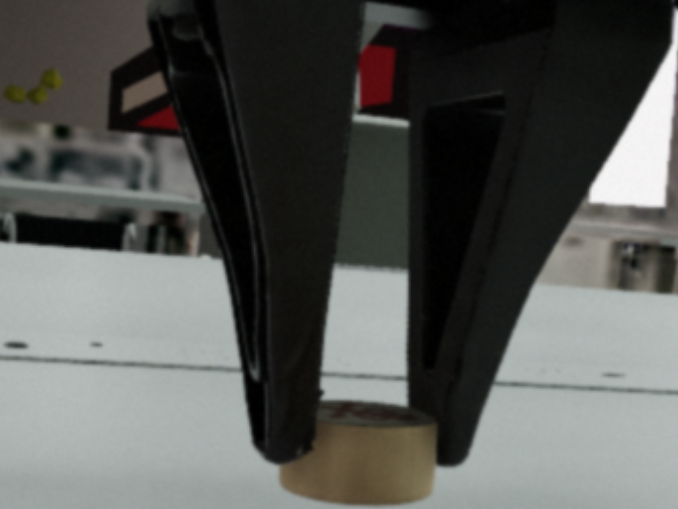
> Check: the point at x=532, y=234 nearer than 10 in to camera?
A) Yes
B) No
A) Yes
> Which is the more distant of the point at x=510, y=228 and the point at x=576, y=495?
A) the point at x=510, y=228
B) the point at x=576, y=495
B) the point at x=576, y=495
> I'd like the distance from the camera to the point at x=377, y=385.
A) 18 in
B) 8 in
A) 18 in
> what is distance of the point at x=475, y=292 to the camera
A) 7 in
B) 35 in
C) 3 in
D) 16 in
A) 7 in
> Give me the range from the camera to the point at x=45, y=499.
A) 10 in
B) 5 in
A) 10 in
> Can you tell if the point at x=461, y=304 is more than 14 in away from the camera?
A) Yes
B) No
B) No
